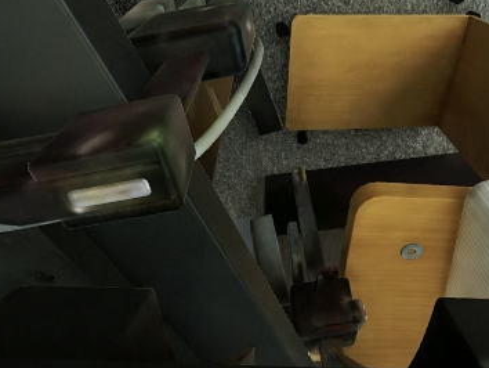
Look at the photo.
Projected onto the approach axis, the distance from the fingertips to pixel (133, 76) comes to 0.9 cm.
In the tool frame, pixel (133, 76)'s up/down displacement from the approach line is 11.0 cm up.
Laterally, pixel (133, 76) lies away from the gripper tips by 5.1 cm to the left.
